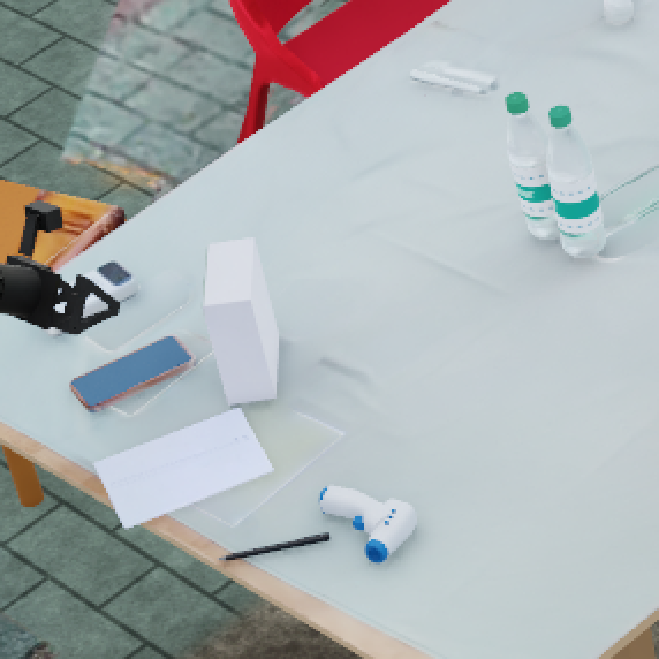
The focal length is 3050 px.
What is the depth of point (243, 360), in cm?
412.2
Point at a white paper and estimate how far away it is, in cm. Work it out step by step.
Location: (185, 461)
Edge pixels: (108, 496), (255, 439)
Span in the image = √((255 - 108)² + (496 - 439)²) = 158 px
Physical span ≈ 21.3 cm
Distance = focal length · physical span / span in the image = 3050 · 21.3 / 158 = 411.2 cm
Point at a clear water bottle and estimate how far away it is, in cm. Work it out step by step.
Location: (574, 190)
Edge pixels: (553, 195), (596, 187)
Span in the image = √((596 - 553)² + (195 - 187)²) = 44 px
Physical span ≈ 6.0 cm
Distance = focal length · physical span / span in the image = 3050 · 6.0 / 44 = 415.9 cm
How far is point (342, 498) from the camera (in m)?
3.931
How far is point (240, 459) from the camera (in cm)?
407.9
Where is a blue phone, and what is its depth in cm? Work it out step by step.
Location: (150, 367)
Edge pixels: (78, 398), (186, 348)
Span in the image = √((186 - 78)² + (398 - 348)²) = 119 px
Physical span ≈ 17.0 cm
Distance = focal length · physical span / span in the image = 3050 · 17.0 / 119 = 435.7 cm
